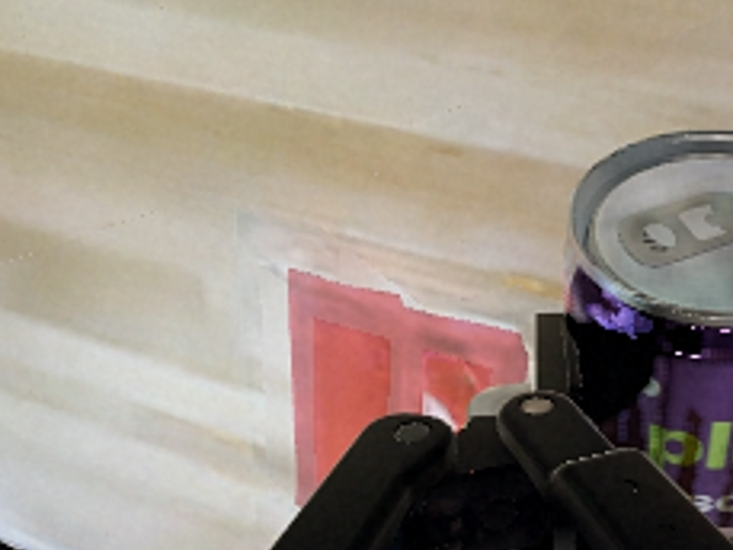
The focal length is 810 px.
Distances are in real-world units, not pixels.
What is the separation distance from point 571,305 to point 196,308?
0.351 m

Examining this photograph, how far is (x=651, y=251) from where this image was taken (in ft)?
0.429

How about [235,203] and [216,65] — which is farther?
[235,203]

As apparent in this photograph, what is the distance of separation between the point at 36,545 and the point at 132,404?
207mm

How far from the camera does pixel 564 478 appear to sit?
0.095m

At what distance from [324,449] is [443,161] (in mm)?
187

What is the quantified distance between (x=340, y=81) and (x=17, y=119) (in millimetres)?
209

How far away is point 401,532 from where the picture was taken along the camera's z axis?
118 mm

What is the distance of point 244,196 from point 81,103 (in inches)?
4.07

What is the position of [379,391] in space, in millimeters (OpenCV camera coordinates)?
(8, 60, 420)

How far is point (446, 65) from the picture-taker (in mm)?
336

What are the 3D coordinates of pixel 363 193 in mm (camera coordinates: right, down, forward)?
(0, -37, 381)

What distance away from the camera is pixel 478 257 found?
363 millimetres

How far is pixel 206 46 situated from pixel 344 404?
0.189 meters

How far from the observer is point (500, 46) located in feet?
1.053

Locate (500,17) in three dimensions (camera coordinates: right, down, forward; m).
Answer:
(0.053, -0.100, 0.317)

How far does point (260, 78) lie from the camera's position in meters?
0.386

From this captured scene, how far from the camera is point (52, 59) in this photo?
44.7 cm

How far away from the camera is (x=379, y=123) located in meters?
0.363
